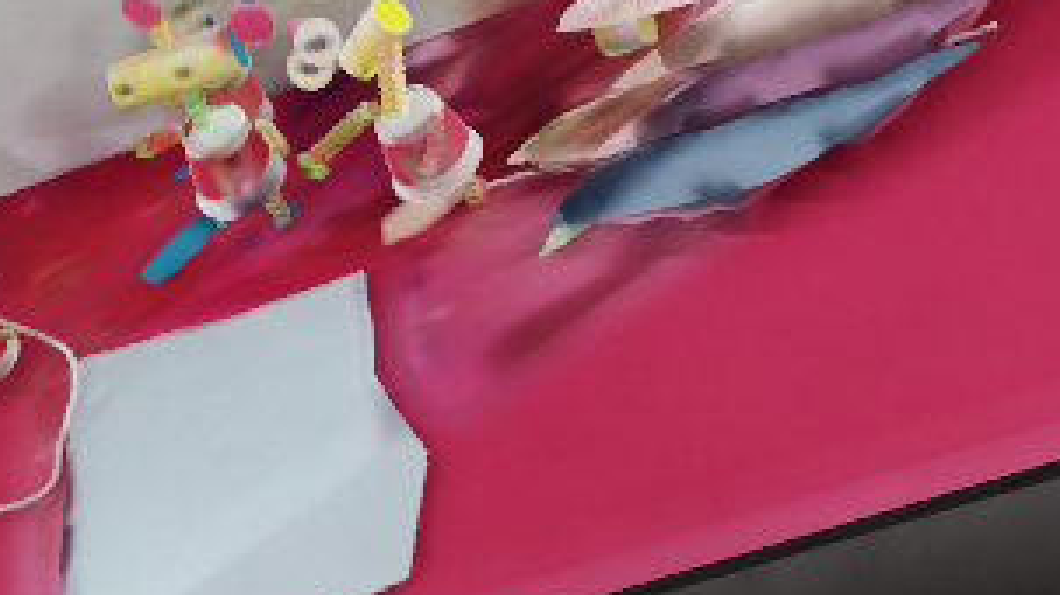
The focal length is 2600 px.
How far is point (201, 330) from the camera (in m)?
2.166
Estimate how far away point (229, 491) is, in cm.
203.6
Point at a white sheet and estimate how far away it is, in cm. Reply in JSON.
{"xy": [183, 509], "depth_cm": 204.5}
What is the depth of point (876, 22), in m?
1.942
